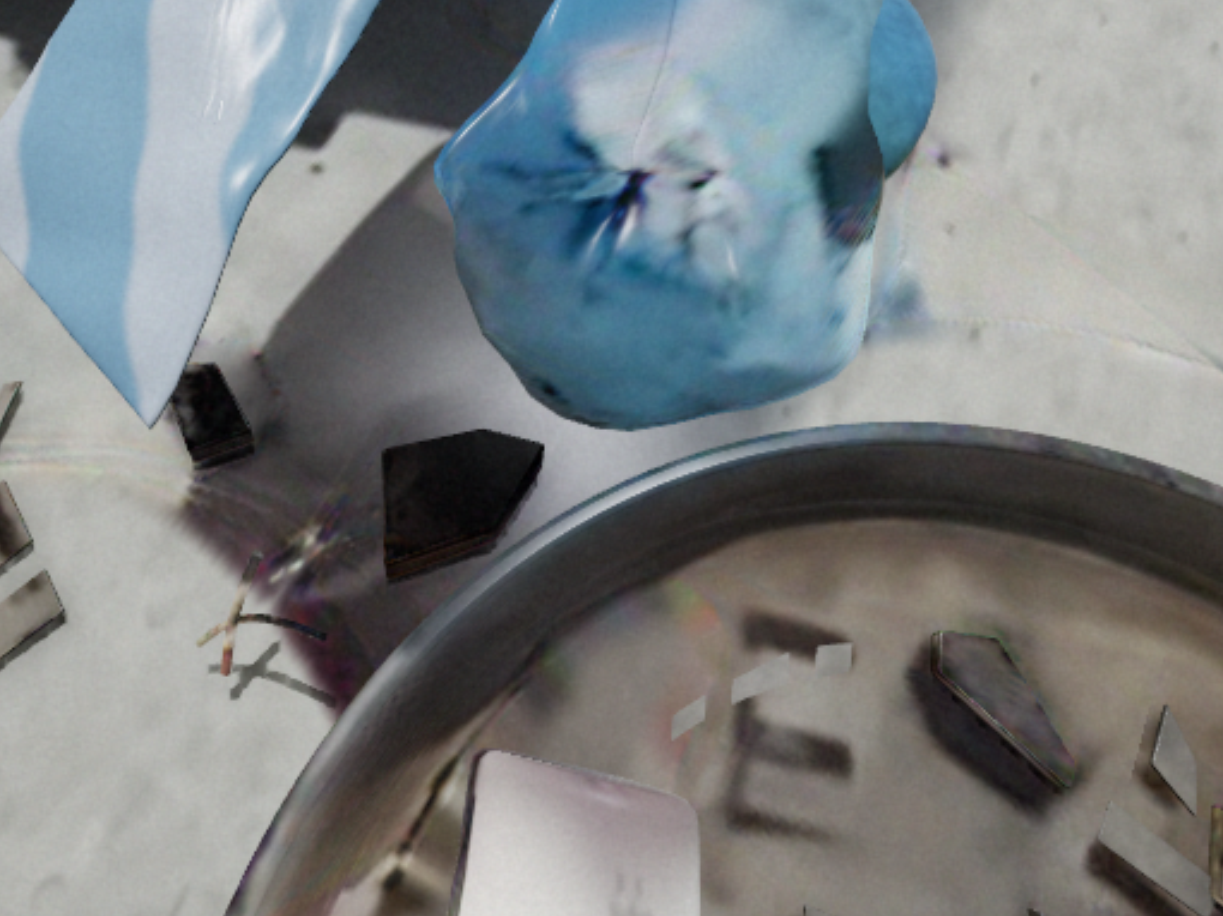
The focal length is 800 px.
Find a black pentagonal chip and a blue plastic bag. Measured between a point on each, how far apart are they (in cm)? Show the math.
Black pentagonal chip: pixel (428, 523), depth ≈ 16.0 cm
Blue plastic bag: pixel (643, 267), depth ≈ 14.8 cm
Offset in the image plane ≈ 6.5 cm
Depth offset = 16.0 - 14.8 = 1.2 cm
Straight-line distance = √(offset in the image plane² + depth offset²) = √(6.5² + 1.2²) = 6.6 cm
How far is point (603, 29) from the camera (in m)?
0.15
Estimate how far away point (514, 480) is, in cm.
16.2
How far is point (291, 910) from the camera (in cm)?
12.2
